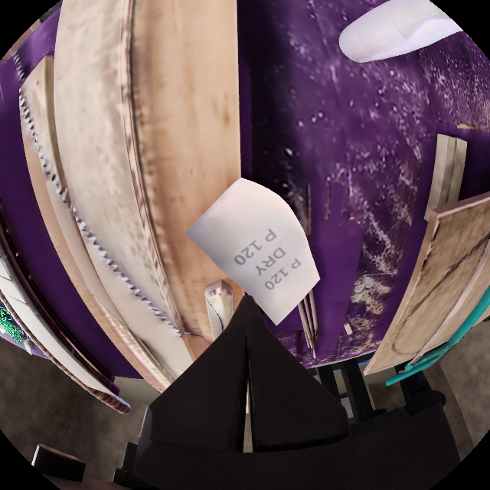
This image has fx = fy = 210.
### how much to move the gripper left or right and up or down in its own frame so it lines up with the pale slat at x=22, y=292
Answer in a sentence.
Go 244 mm to the left and 32 mm down.

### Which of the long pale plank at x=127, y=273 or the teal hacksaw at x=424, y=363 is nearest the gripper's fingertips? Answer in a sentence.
It's the long pale plank.

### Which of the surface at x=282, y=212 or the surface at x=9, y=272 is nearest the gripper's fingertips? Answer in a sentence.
It's the surface at x=282, y=212.

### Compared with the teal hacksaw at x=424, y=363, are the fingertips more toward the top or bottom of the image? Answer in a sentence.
The fingertips are nearer the top of the image than the teal hacksaw at x=424, y=363.

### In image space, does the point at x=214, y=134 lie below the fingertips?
No.

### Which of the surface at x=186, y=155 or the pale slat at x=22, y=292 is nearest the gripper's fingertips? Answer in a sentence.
It's the surface at x=186, y=155.

